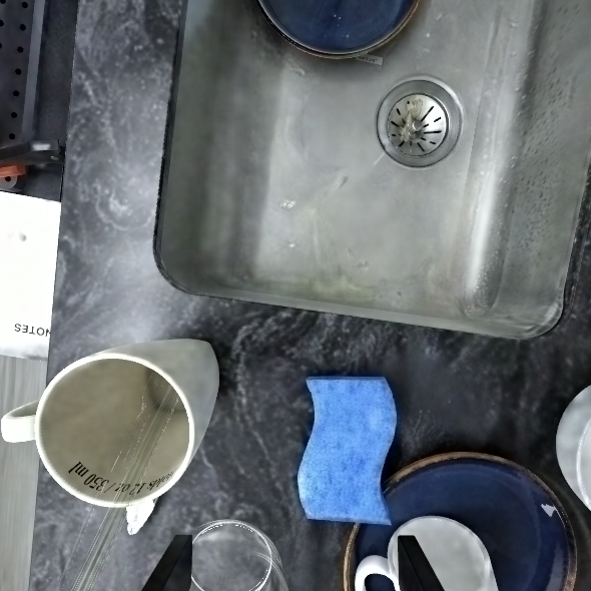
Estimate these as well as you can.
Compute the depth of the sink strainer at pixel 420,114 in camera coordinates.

439 mm

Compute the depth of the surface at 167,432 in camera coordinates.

249 mm

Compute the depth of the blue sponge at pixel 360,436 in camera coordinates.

250 mm

